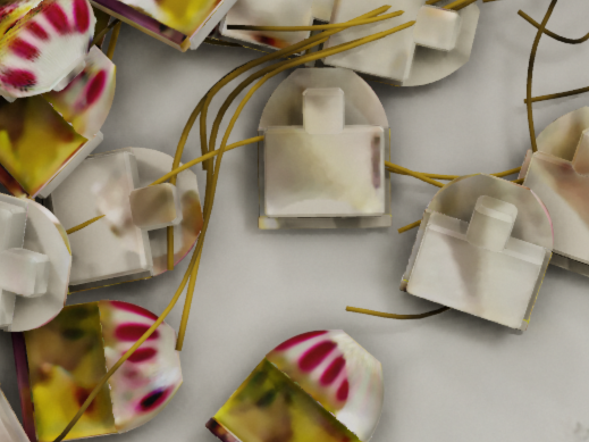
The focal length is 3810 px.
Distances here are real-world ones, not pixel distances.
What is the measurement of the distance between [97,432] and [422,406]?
0.281 ft

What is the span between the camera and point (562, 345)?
1004 mm

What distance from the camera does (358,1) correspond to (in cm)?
99.6

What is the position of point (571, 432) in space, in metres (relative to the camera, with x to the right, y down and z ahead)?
(0.073, 0.055, 1.002)

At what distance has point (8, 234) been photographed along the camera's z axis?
38.55 inches

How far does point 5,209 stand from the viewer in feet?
3.211

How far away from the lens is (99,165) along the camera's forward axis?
3.265ft

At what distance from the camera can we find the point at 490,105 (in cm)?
101.1

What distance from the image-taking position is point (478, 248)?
3.225 feet

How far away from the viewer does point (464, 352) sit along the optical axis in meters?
1.004

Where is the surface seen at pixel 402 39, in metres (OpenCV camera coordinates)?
(0.028, -0.047, 0.997)

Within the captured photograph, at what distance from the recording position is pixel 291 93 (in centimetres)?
100.0

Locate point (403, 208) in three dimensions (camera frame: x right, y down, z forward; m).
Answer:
(0.029, -0.003, 1.008)
